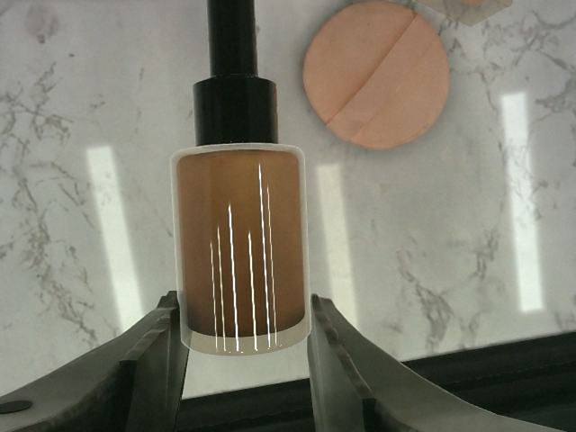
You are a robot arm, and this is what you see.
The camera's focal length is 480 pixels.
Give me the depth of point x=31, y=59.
About 195 mm

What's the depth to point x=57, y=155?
About 201 mm

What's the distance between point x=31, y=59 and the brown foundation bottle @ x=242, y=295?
About 146 mm

